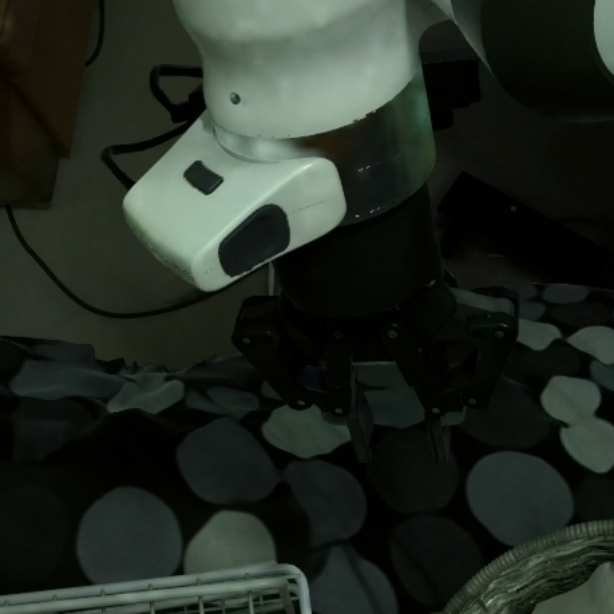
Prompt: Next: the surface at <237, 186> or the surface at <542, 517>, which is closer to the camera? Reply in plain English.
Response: The surface at <237, 186> is nearer.

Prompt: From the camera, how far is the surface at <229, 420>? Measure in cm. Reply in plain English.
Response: I'd estimate 106.4 cm.

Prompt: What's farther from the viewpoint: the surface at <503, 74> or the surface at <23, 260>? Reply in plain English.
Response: the surface at <23, 260>

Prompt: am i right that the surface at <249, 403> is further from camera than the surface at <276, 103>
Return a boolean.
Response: True

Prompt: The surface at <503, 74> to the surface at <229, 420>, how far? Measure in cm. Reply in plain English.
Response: The distance is about 72.9 cm.

